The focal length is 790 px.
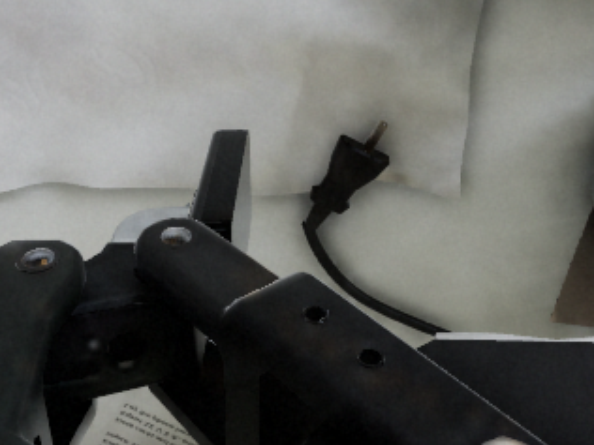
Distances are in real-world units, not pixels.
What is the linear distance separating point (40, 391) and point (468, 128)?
30.2 cm

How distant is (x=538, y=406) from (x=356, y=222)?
30.5 cm

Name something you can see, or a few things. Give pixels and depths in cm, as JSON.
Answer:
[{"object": "black power cord", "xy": [346, 177], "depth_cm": 36.1}]

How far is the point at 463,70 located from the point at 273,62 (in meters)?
0.083

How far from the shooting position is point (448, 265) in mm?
409

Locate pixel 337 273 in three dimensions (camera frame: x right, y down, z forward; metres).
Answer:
(0.020, 0.024, 0.403)

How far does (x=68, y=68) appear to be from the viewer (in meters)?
0.341

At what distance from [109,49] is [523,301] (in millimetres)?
244

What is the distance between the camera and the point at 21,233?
39.6 centimetres

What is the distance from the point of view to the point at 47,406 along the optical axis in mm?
116

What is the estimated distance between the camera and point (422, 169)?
1.196ft

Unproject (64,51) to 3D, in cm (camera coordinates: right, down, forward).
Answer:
(-10.0, -7.4, 33.6)

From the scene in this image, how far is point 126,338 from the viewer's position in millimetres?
114

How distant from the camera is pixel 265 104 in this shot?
0.351 m

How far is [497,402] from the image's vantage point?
9.2cm
